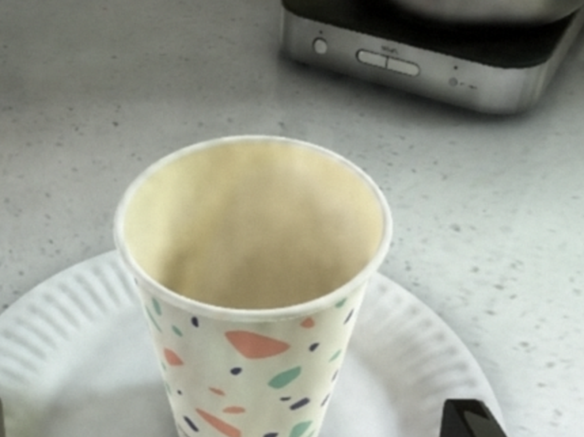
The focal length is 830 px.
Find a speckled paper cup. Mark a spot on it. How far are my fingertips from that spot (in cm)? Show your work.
Where the fingertips would meet: at (226, 404), depth ≈ 17.5 cm
Speckled paper cup: at (228, 277), depth ≈ 33.5 cm
Forward = object depth - fingertip depth = 33.5 - 17.5 = 16.0 cm
Right of the fingertips ≈ 0.5 cm
Down from the fingertips ≈ -3.4 cm
Straight-line distance = √(forward² + right² + down²) = √(16.0² + 0.5² + (-3.4)²) = 16.4 cm
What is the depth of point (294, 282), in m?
0.331
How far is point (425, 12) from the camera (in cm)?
48.7
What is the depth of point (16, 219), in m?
0.445
